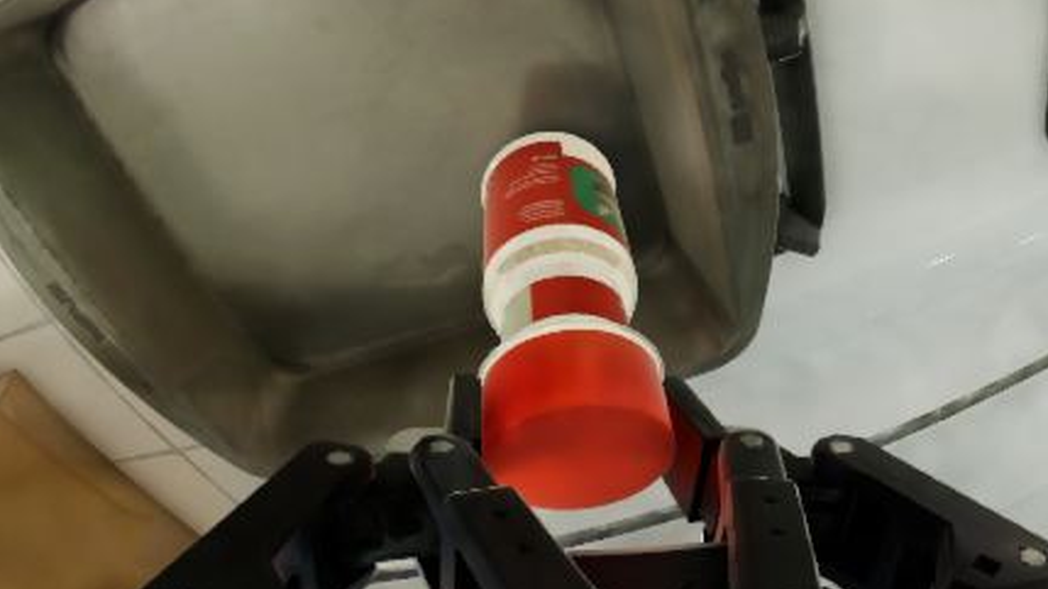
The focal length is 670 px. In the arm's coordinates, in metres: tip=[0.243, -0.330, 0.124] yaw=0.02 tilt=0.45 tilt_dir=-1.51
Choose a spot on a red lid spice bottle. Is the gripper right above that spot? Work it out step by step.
Red lid spice bottle: at (541, 216)
Spot straight below the gripper: (545, 274)
Error right in the picture ≈ -0.005 m
Error up in the picture ≈ 0.032 m
Picture right, in the arm's axes = (cos(yaw), sin(yaw)) = (cos(0.02), sin(0.02)) = (1.000, 0.020)
Picture up, in the arm's axes = (-sin(yaw), cos(yaw)) = (-0.020, 1.000)
Move = error right * picture right + error up * picture up = -0.005 * (1.000, 0.020) + 0.032 * (-0.020, 1.000) = (-0.006, 0.032) m
Target = tip + move = (0.243, -0.330) + (-0.006, 0.032) = (0.237, -0.298) m
Length of the move = sqrt((-0.006)^2 + 0.032^2) = 0.033 m
Lined up (within 0.02 m)? 0.033 >= 0.02, so no
